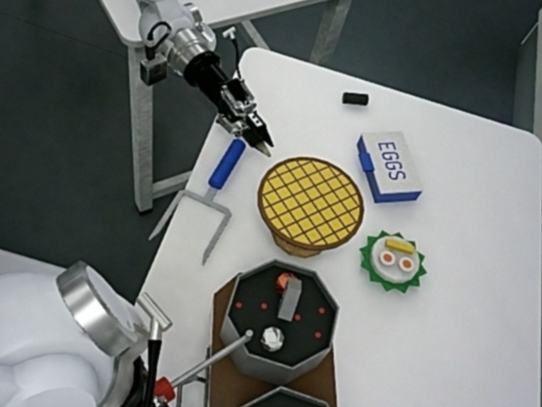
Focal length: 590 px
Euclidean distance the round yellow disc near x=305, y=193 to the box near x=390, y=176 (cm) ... 19.1
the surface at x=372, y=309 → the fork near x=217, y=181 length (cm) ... 31.3
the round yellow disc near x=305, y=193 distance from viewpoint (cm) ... 87.8
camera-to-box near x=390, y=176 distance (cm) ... 99.4
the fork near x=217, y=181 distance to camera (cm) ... 94.3
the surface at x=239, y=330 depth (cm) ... 70.4
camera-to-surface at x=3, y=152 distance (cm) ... 176.1
